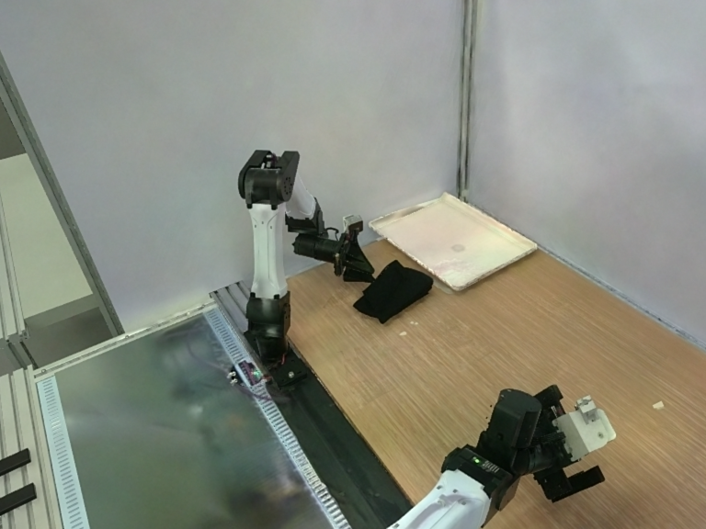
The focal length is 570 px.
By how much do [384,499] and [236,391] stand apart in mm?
400

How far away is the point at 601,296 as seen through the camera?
4.385 ft

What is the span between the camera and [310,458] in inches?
41.29

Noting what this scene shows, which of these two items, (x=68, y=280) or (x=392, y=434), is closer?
(x=392, y=434)

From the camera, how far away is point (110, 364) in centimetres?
130.4

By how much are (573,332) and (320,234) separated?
0.642 meters

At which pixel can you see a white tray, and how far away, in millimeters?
[473,251], 1522 millimeters

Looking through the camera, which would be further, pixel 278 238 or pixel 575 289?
pixel 575 289

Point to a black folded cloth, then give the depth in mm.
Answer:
(401, 283), 1372 mm

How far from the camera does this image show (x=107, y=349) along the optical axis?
1345mm

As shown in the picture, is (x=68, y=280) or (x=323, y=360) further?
(x=68, y=280)

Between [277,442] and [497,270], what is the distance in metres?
0.708

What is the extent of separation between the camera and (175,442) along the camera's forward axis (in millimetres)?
1113

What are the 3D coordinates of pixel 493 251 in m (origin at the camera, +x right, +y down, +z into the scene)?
(0.379, -0.036, 1.514)

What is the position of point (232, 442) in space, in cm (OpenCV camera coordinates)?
(-23.2, 34.2, 109.9)

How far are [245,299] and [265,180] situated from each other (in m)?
0.436

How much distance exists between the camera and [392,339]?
1283mm

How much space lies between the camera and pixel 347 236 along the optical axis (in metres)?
1.384

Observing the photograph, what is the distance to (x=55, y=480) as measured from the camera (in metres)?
1.073
